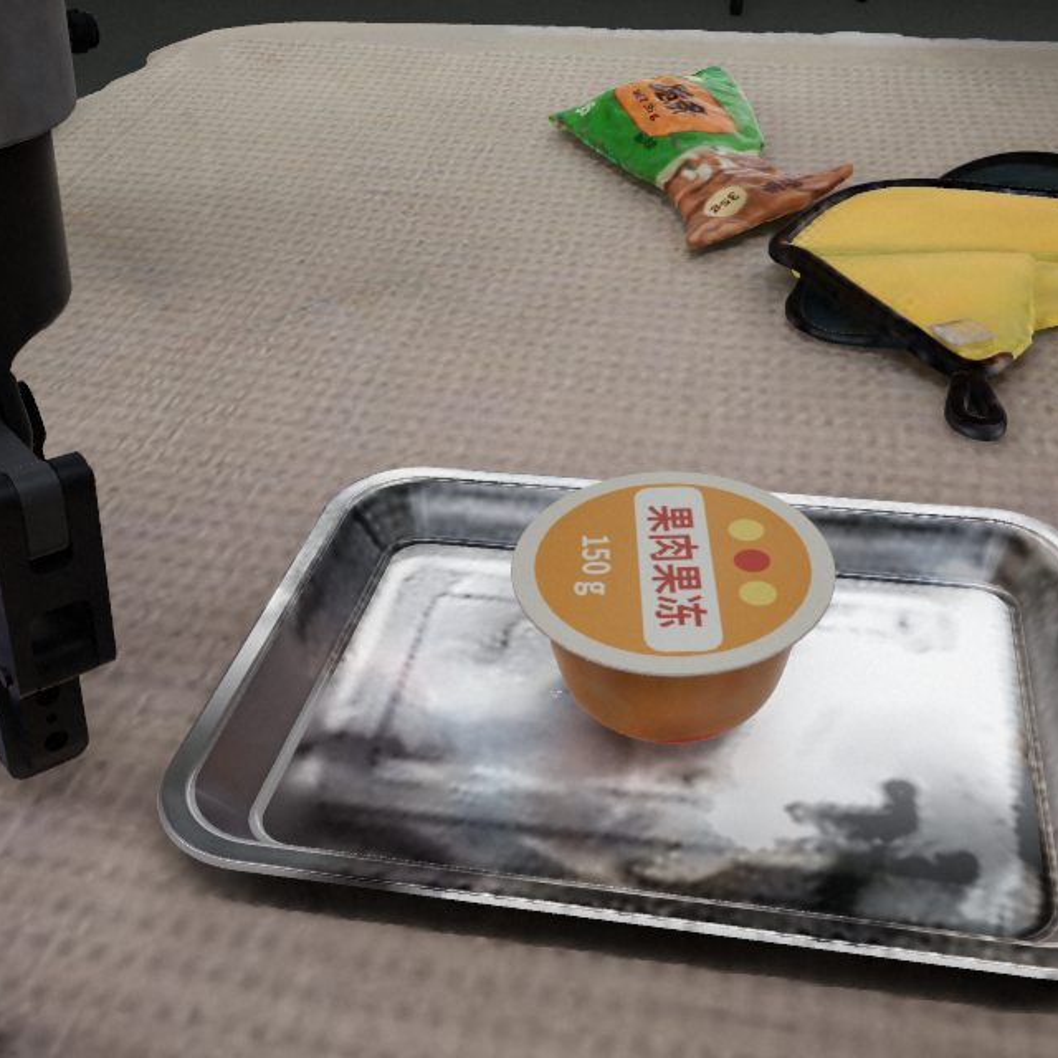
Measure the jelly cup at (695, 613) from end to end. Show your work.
Physical size ≈ 8.3 cm
Edges: (540, 512), (783, 671)
Size in the image = √((783 − 540)² + (671 − 512)²) = 290 px
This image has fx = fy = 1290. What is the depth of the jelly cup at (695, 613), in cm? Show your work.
Distance from the camera = focal length × physical size ÷ size in the image = 1290 × 8.3 ÷ 290 = 36.9 cm
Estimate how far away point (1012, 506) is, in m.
0.459
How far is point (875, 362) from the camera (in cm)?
54.2
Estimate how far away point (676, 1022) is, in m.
0.302
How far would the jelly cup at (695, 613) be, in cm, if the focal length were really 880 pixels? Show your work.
Distance from the camera = focal length × physical size ÷ size in the image = 880 × 8.3 ÷ 290 = 25.2 cm
